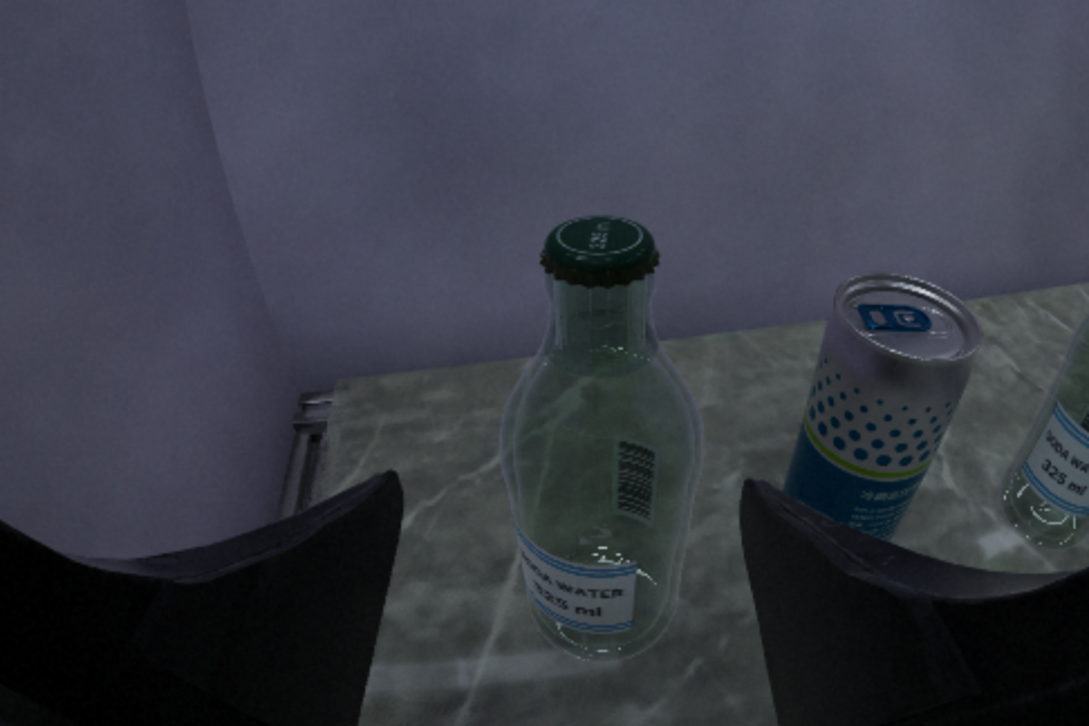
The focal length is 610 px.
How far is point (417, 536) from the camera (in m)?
0.268
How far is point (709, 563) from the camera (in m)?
0.255
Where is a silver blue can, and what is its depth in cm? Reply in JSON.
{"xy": [888, 321], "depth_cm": 17.9}
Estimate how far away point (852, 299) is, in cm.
19.7
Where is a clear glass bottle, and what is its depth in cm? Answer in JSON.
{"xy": [583, 581], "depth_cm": 17.7}
